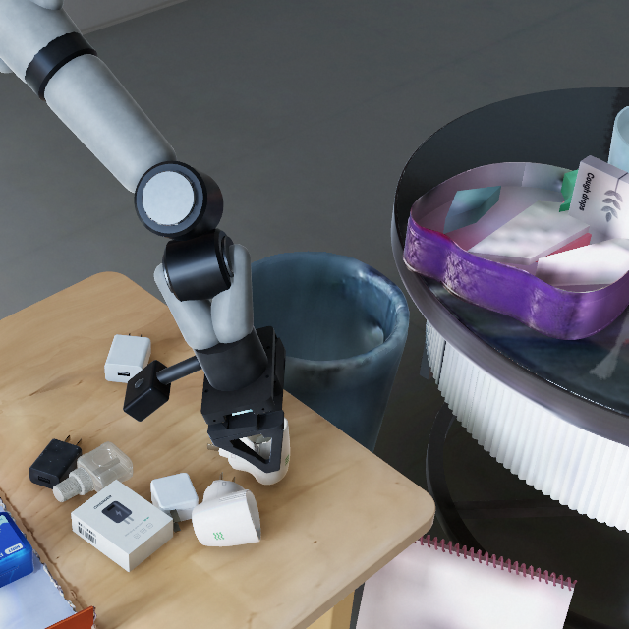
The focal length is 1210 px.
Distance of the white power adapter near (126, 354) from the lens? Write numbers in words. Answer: Fifty inches.
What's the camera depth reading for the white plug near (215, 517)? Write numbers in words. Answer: Forty-two inches.
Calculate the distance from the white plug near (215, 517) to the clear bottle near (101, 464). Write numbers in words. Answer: Five inches.
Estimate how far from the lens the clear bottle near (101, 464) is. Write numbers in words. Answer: Forty-four inches.
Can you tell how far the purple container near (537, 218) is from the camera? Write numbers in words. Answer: Fifty-three inches.
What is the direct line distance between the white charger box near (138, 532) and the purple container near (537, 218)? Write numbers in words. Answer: Twenty-two inches.
